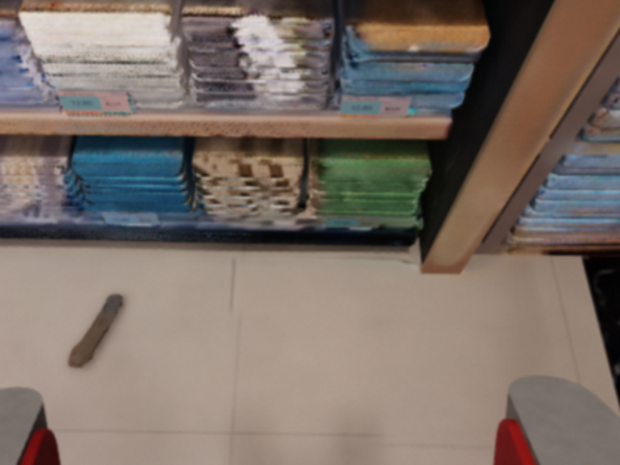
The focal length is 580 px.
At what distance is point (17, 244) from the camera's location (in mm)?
1114

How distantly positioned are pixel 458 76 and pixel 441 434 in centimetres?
57.8

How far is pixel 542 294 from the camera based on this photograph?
1.127 m

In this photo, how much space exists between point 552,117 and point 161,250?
723 millimetres

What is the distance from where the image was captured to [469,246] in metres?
1.042

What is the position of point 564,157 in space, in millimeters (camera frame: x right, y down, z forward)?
(386, -113, 915)

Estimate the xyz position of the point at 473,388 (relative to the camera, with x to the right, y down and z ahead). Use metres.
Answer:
(0.283, 0.271, 1.027)

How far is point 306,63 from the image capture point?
2.488 ft

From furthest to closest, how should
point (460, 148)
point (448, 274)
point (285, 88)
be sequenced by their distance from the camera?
point (448, 274), point (460, 148), point (285, 88)

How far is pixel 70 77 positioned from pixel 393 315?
676 mm

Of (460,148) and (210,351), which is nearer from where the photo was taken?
(460,148)

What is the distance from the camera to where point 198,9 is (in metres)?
0.712

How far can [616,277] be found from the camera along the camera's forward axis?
3.791ft

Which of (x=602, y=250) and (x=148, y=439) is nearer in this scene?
(x=148, y=439)

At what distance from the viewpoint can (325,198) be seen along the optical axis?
1.006 metres

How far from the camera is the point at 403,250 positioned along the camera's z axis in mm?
1157

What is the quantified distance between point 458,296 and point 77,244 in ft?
2.425
